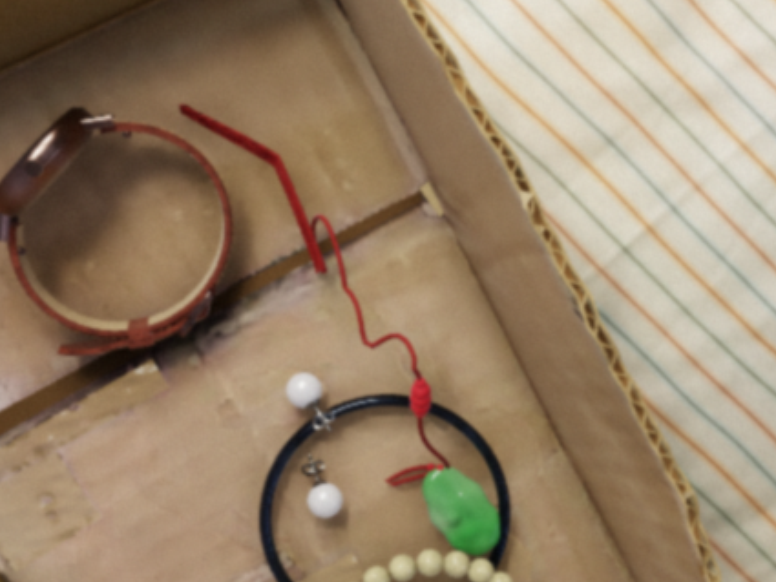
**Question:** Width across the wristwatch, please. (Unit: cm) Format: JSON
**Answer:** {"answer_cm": 5.3}

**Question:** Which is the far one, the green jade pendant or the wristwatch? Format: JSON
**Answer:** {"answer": "green jade pendant"}

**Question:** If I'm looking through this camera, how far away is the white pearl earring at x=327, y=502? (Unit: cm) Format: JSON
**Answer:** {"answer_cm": 25.6}

